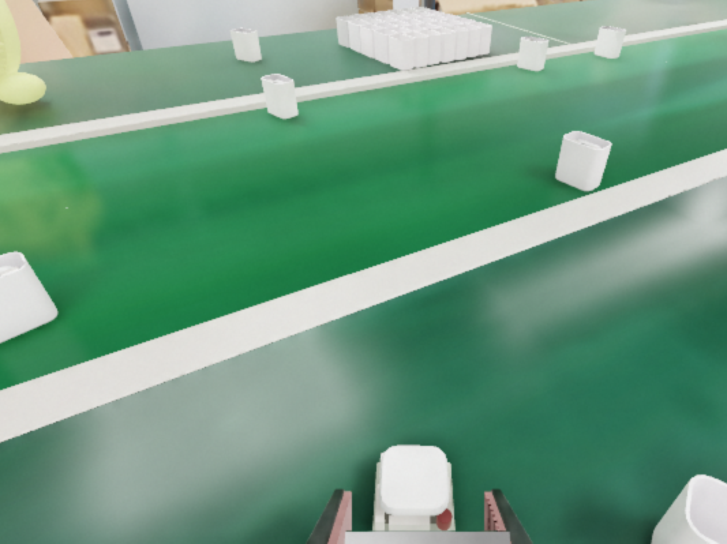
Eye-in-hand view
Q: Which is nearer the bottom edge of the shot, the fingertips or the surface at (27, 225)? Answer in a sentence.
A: The fingertips are closer to the bottom edge than the surface at (27, 225).
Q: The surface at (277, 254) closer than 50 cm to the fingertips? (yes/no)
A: yes
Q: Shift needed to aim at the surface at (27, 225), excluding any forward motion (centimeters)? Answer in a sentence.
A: 34.8 cm left and 14.5 cm up should do it.
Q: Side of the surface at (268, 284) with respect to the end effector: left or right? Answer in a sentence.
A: Pretty sure it's left.
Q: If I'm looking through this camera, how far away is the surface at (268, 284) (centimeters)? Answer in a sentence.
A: The surface at (268, 284) sits about 35.6 cm away.
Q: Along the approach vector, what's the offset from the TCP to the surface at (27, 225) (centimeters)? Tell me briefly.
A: The surface at (27, 225): 22.0 cm.
